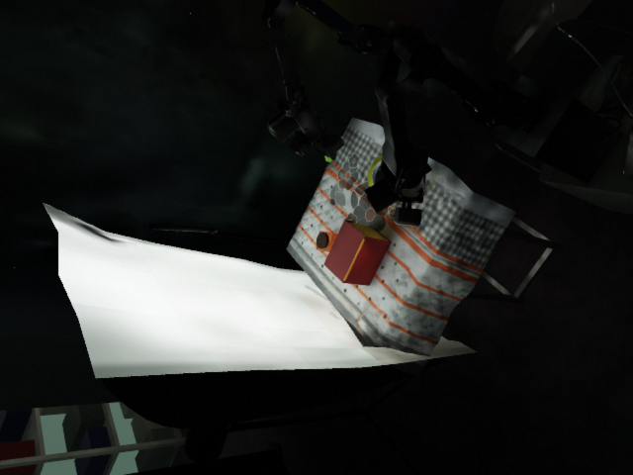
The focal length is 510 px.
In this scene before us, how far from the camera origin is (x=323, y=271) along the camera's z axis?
1548 millimetres

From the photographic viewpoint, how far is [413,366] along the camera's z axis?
1367 mm

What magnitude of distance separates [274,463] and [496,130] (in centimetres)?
218.5

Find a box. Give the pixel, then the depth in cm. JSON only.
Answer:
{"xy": [366, 253], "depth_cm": 132.4}

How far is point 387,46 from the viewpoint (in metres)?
1.40

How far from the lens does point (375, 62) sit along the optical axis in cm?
150.2

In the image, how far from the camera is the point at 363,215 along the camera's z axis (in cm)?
145.3

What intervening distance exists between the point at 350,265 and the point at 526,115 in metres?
0.54

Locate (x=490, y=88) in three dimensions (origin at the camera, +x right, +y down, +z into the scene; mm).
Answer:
(349, -299, 1021)

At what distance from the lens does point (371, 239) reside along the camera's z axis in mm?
1308

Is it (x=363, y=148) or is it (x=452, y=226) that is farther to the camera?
(x=363, y=148)

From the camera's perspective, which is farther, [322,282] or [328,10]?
[322,282]

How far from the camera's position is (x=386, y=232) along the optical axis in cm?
137.6

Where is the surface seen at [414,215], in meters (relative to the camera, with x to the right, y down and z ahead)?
(0.229, -0.052, 1.184)

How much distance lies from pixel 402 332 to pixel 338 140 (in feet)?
1.77

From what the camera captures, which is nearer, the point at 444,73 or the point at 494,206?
the point at 444,73

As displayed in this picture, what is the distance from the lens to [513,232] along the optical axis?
5.058 ft

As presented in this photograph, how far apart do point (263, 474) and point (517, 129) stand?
2.18 metres
